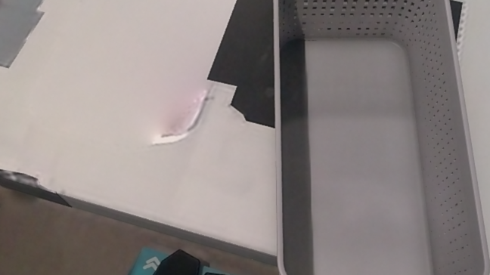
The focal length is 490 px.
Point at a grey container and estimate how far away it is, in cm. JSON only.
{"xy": [339, 198], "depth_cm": 26.4}
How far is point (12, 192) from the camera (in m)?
1.074
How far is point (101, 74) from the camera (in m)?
0.294
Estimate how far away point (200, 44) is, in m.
0.300
